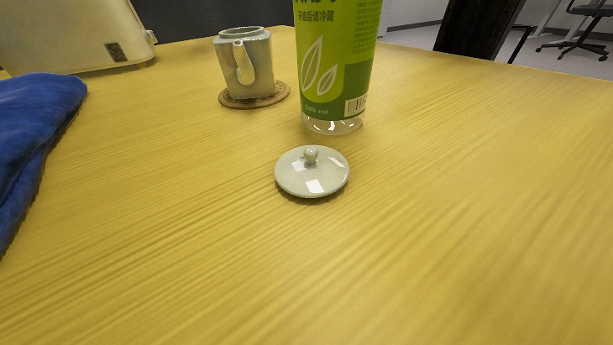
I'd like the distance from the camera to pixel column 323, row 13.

Roughly 4.8 inches.

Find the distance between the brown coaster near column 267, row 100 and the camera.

9.5 inches.

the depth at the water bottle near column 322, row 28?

Looks like 5.1 inches.

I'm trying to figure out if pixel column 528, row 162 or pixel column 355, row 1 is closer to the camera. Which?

Pixel column 355, row 1, I think.

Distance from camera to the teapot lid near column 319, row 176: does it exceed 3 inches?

yes

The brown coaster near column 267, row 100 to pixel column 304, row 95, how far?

Roughly 3.5 inches in a straight line.

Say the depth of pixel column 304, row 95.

It's 6.7 inches away.

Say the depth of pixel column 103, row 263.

Roughly 4.3 inches from the viewpoint.

